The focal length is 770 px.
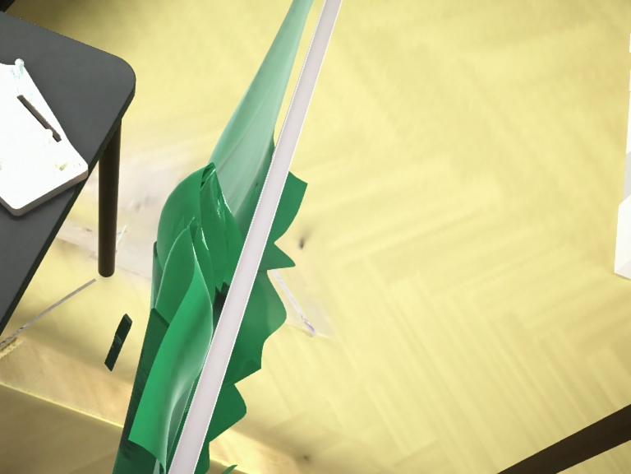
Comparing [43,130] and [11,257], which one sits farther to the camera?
[43,130]

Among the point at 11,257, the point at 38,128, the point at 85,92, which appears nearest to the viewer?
the point at 11,257

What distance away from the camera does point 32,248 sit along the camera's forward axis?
3.516 feet

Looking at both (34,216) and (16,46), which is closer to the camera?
(34,216)

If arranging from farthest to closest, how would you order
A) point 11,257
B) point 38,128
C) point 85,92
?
point 85,92, point 38,128, point 11,257

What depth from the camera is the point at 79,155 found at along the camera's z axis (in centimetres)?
113.7

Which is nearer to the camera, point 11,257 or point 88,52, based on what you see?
point 11,257

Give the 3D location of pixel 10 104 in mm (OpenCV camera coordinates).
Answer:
(-454, -196, 1150)

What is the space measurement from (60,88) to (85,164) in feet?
0.531

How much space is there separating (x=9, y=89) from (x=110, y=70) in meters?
0.163

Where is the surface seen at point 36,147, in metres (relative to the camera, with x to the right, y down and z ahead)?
(-0.406, -0.130, 1.126)

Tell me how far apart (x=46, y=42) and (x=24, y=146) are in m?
0.222

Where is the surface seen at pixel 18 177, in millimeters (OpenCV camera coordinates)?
(-420, -84, 1096)

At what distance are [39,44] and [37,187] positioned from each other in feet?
0.938

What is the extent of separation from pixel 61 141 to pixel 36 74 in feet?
0.487

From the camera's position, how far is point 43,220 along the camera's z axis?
1096 millimetres

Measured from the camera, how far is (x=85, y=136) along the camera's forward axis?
1180 mm

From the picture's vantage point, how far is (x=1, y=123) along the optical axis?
1.132 m

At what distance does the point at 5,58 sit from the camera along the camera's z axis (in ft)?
3.983

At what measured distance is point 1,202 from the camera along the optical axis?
1.090 metres

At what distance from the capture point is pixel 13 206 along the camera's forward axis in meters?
1.072

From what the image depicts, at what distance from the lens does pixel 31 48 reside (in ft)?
4.053

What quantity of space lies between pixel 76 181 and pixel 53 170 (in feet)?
0.117
